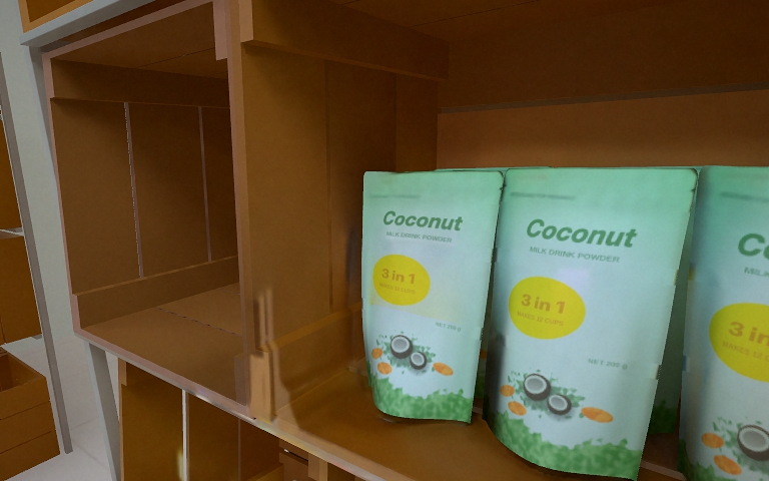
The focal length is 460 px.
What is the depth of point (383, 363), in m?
0.438
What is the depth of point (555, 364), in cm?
35.4
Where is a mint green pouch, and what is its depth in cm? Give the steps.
Position in the image: (415, 363)
Edge pixels: (426, 418), (433, 172)
Apparent size = √((433 − 426)² + (418 − 172)²) = 246 px
True size ≈ 22.8 cm
Distance from the camera = focal length × true size ÷ apparent size = 460 × 22.8 ÷ 246 = 42.6 cm
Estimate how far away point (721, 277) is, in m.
0.326
